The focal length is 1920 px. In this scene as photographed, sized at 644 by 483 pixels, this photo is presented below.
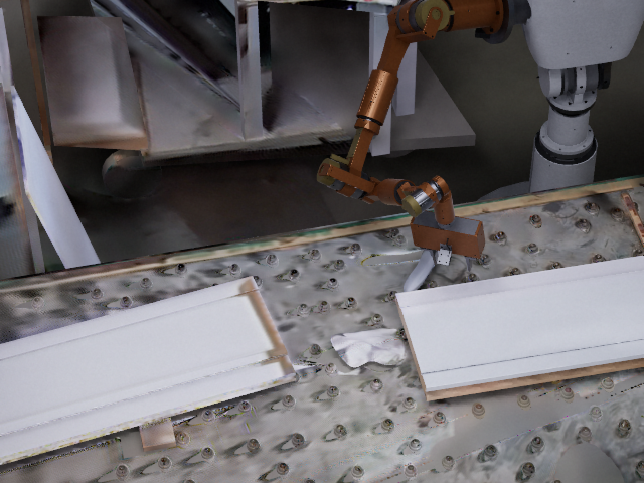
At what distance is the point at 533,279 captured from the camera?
172.17 inches

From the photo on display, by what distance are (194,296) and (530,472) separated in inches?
33.90

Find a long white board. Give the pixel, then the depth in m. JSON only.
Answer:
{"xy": [565, 342], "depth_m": 4.232}

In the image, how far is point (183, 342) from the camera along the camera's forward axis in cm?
424.2

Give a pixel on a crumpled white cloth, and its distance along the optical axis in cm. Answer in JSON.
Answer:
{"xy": [352, 349], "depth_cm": 426.6}

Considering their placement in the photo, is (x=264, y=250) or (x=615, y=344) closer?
(x=615, y=344)

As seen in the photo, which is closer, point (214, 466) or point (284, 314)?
point (214, 466)

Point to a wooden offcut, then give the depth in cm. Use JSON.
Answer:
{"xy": [163, 436], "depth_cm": 411.2}

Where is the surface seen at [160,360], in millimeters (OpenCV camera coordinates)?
(-354, 262, 4207)

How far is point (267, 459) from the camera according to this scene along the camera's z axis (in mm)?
4089

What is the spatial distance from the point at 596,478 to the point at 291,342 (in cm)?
75.0

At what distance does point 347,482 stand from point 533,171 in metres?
1.238

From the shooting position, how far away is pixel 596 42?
4555mm

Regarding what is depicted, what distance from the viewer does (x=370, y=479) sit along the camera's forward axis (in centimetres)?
405.1

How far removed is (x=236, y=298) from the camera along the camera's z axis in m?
4.331

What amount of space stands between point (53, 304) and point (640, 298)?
52.53 inches

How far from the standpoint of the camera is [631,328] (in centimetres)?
425.9

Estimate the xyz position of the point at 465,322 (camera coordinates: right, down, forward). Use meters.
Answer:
(0.320, 0.181, 4.273)

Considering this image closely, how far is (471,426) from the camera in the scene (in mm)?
4145
